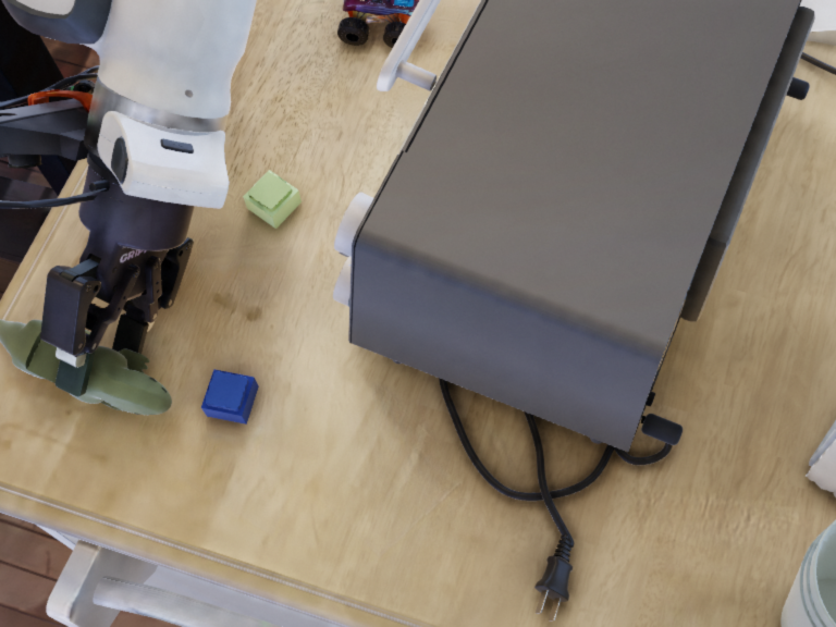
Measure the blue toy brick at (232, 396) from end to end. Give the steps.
Actual span ≈ 3.6 cm
Edge pixels: (206, 391), (253, 401)
Apparent span = √((253 - 206)² + (401 - 391)²) = 48 px
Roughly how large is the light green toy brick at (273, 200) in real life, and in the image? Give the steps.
Actual span ≈ 3.7 cm
Edge pixels: (256, 182), (288, 215)
Apparent span = √((288 - 256)² + (215 - 182)²) = 46 px
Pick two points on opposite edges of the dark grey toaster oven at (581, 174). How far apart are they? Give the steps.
Actual span ≈ 21.7 cm
Edge pixels: (421, 110), (732, 235)
Apparent span = √((732 - 421)² + (235 - 110)²) = 335 px
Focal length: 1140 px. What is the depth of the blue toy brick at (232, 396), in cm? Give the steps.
Depth = focal length × actual span / apparent span = 1140 × 3.6 / 48 = 85.5 cm
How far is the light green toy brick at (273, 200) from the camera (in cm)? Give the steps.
Depth = focal length × actual span / apparent span = 1140 × 3.7 / 46 = 91.7 cm
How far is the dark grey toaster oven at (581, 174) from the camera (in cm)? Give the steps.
Depth = focal length × actual span / apparent span = 1140 × 21.7 / 335 = 73.8 cm
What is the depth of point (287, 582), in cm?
82.0
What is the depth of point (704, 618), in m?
0.81
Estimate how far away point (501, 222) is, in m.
0.71
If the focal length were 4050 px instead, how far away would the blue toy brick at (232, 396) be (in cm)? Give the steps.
Depth = focal length × actual span / apparent span = 4050 × 3.6 / 48 = 303.8 cm
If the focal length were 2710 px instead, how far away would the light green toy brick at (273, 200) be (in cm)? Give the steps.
Depth = focal length × actual span / apparent span = 2710 × 3.7 / 46 = 218.0 cm
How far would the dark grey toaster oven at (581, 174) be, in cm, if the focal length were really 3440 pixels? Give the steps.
Depth = focal length × actual span / apparent span = 3440 × 21.7 / 335 = 222.8 cm
